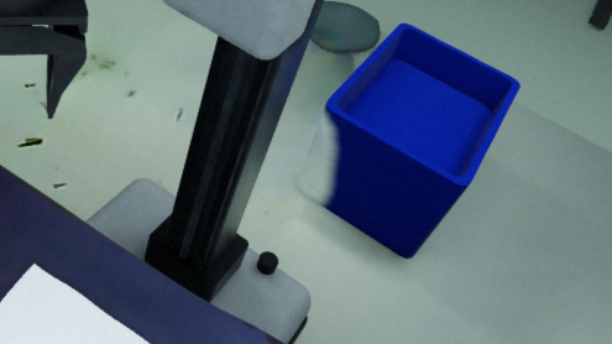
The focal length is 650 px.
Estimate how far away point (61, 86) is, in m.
0.46
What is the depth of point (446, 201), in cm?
152.4
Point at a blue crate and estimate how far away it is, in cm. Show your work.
Location: (365, 135)
Edges: (327, 100), (474, 175)
Apparent span = √((474 − 327)² + (175 − 100)²) = 165 px
Real span ≈ 38.5 cm
Distance = focal length × real span / apparent span = 650 × 38.5 / 165 = 151.7 cm
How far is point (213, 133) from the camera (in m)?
1.01
